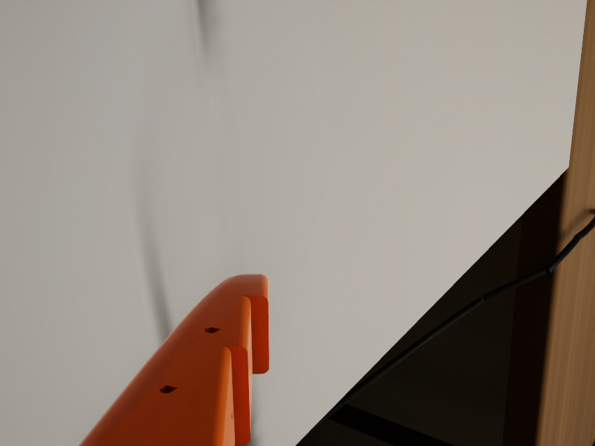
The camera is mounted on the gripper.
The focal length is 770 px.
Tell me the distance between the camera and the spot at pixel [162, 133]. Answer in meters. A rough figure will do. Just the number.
0.15
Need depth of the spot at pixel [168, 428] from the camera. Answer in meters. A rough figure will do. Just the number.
0.07
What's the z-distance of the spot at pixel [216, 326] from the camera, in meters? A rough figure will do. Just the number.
0.08
